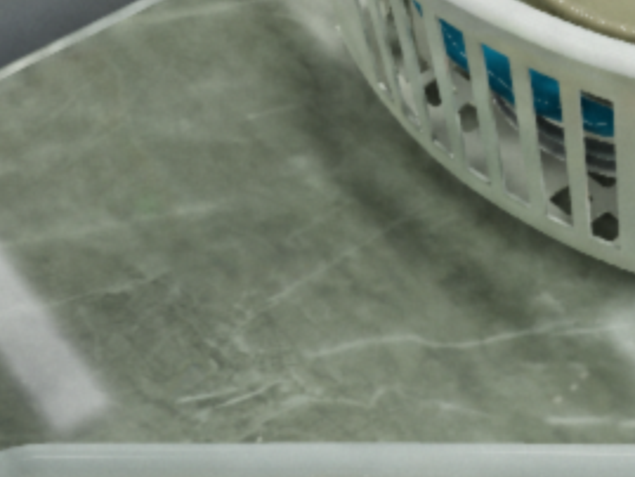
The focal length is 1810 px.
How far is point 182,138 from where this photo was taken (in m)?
0.838

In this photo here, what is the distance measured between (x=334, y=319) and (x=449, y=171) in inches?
3.69

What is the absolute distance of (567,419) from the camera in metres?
0.718

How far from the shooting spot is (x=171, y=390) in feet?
2.460

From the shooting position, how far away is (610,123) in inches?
27.84

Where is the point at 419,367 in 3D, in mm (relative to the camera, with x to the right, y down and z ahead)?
(42, 53, 743)

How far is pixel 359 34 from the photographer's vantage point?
783 millimetres

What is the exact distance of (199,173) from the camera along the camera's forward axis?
0.823 m

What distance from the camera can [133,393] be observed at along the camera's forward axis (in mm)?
751

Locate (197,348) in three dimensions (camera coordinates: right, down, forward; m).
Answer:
(-0.050, 0.046, 0.762)

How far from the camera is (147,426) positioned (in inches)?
29.15

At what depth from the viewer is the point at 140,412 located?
2.444 feet

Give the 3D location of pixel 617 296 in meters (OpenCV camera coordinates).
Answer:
(0.126, 0.024, 0.753)
